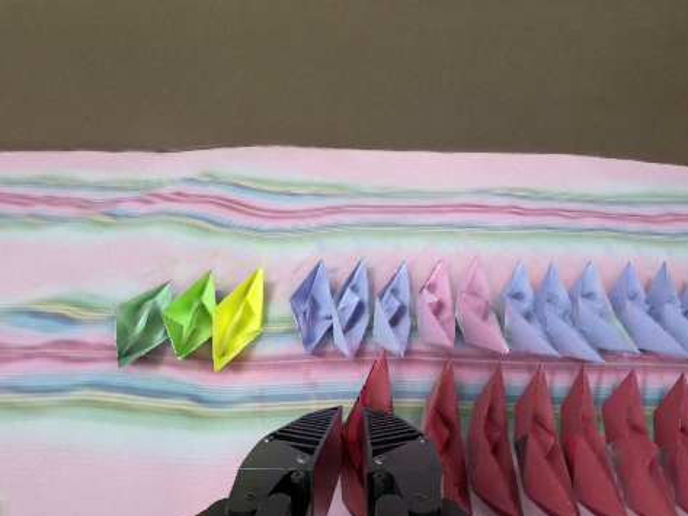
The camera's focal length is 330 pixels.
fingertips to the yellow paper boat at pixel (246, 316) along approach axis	10 centimeters.
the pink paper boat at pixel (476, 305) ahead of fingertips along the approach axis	8 centimeters.
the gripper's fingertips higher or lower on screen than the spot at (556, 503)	Higher.
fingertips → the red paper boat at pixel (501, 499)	9 centimeters.
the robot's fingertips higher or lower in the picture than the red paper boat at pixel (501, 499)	Higher.
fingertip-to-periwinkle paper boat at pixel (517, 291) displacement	12 centimeters to the right / 7 centimeters up / 10 centimeters forward.
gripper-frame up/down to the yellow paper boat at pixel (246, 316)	5 centimeters up.
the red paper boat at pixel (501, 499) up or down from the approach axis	Down.
